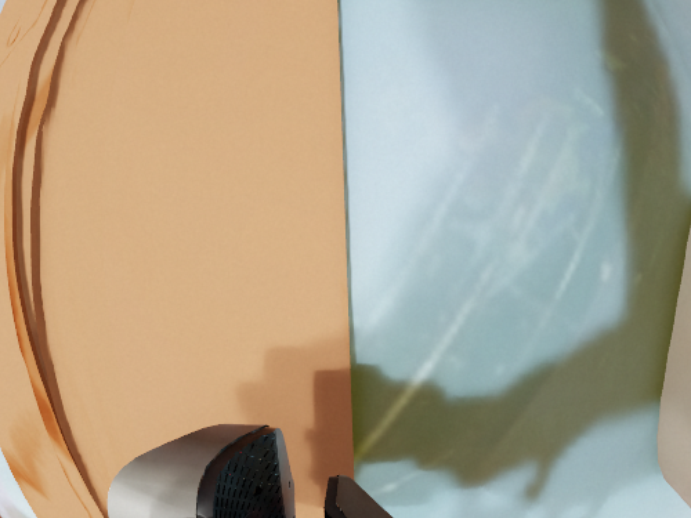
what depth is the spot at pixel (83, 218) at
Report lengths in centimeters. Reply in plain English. The z-distance from the camera to the spot at pixel (83, 218) is 8.9 cm.
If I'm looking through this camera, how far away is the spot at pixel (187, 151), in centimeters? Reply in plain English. The camera is separated from the spot at pixel (187, 151) by 8.6 cm.
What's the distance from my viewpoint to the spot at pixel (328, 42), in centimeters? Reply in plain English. From where the picture was taken, the spot at pixel (328, 42) is about 8.3 cm away.
